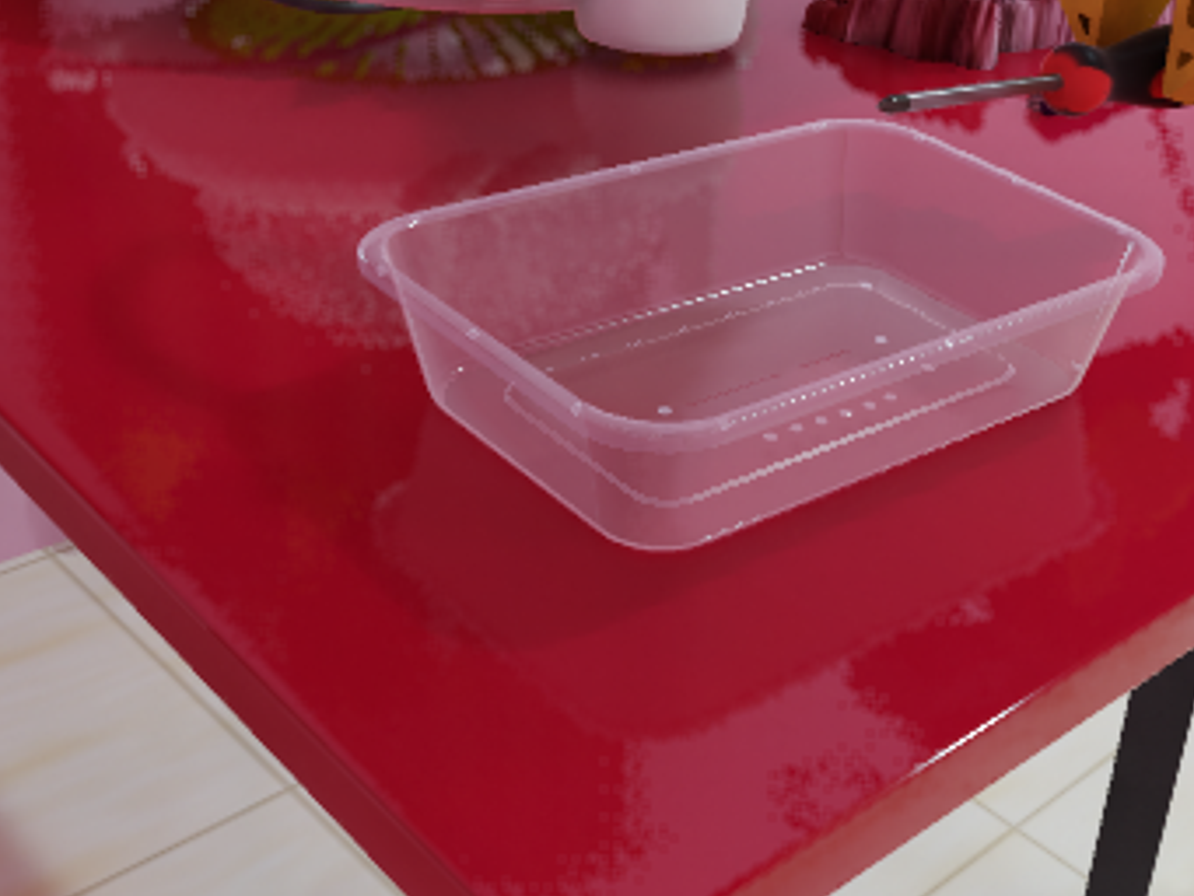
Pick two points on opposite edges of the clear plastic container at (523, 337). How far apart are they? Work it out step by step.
Physical span ~ 18.0 cm
Edge pixels: (438, 405), (1154, 243)
Span in the image = sqrt((1154 - 438)**2 + (405 - 243)**2) = 734 px
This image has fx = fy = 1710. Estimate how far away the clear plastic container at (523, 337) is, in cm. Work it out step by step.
Depth = focal length * physical span / span in the image = 1710 * 18.0 / 734 = 41.9 cm
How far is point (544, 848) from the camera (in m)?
0.282
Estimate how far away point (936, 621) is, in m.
0.347
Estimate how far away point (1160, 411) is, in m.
0.434
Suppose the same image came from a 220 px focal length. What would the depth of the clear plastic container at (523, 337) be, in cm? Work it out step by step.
Depth = focal length * physical span / span in the image = 220 * 18.0 / 734 = 5.4 cm
